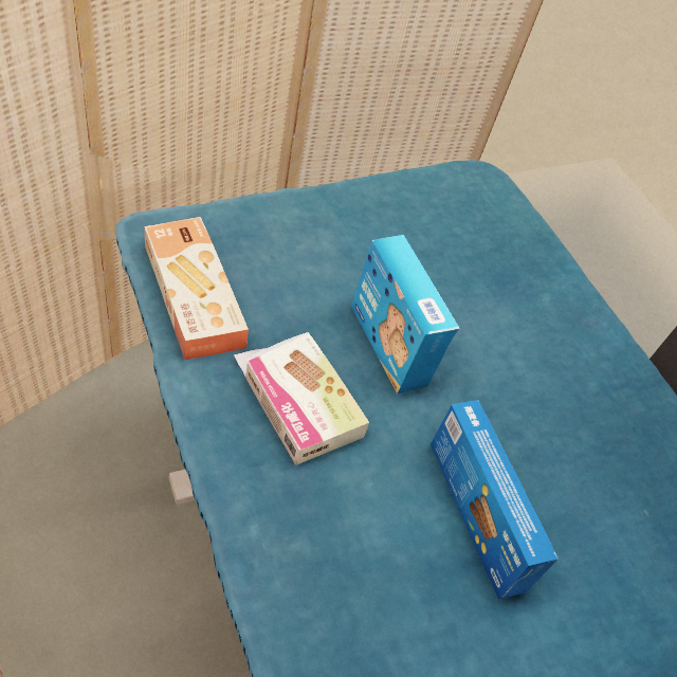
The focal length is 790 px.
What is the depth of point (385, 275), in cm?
105.8
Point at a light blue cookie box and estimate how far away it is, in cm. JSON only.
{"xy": [395, 316], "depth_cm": 105.6}
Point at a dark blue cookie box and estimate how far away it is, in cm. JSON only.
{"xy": [485, 462], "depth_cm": 92.7}
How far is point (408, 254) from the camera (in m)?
1.066
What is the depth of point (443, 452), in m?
1.014
